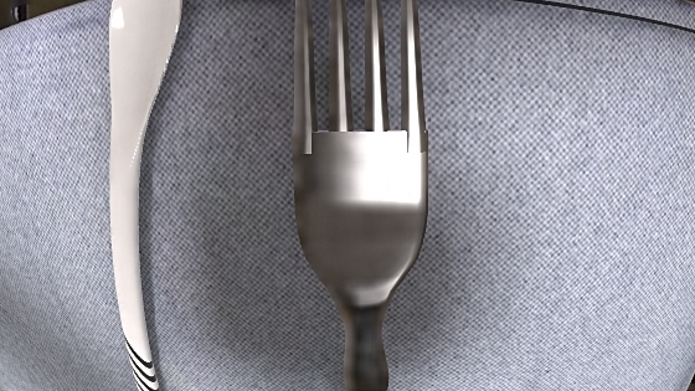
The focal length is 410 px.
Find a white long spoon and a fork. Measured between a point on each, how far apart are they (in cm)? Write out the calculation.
White long spoon: at (147, 0), depth: about 9.4 cm
Fork: at (374, 250), depth: about 7.4 cm
Offset across the image: about 8.9 cm
Depth offset = 9.4 - 7.4 = 2.0 cm
Total distance = sqrt(offset across the image^2 + depth offset^2) = sqrt(8.9^2 + 2.0^2) = 9.1 cm
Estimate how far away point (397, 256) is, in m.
0.074
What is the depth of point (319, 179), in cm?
7.5
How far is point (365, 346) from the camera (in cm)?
7.7
